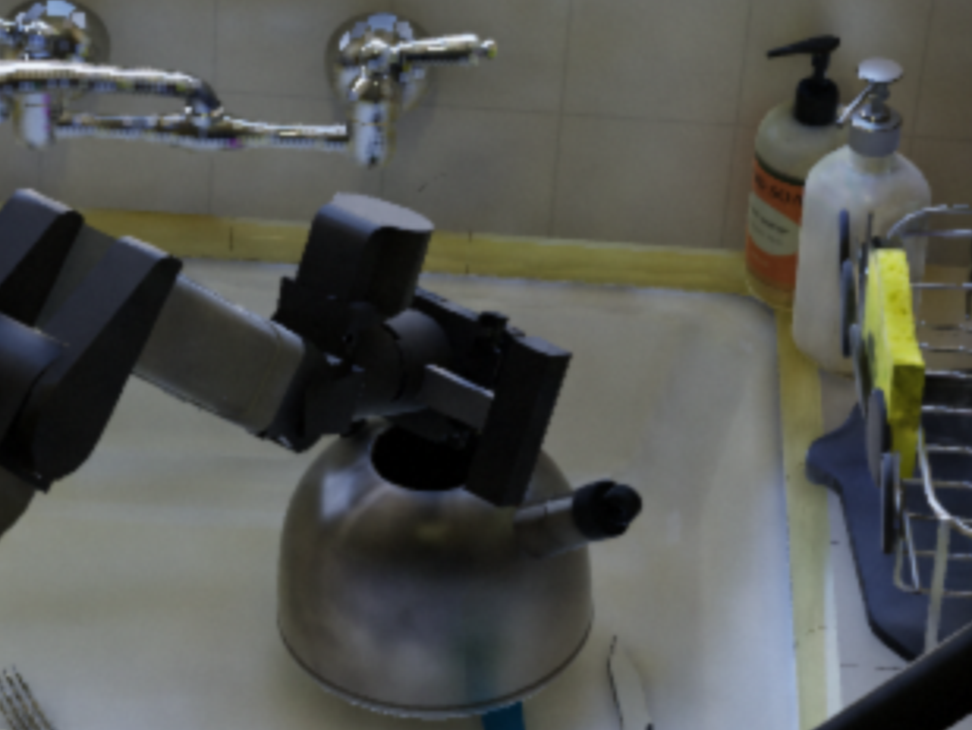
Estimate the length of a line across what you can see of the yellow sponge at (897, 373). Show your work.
Physical size ≈ 13.8 cm
Opposite edges: (874, 236), (913, 468)
Apparent size = √((913 − 874)² + (468 − 236)²) = 235 px
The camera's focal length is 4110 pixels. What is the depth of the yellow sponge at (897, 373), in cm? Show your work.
Depth = focal length × physical size ÷ apparent size = 4110 × 13.8 ÷ 235 = 241.4 cm
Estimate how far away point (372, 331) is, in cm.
223.5
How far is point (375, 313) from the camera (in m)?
2.19
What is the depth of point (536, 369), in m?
2.23
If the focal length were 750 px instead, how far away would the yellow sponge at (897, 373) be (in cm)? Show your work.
Depth = focal length × physical size ÷ apparent size = 750 × 13.8 ÷ 235 = 44.0 cm
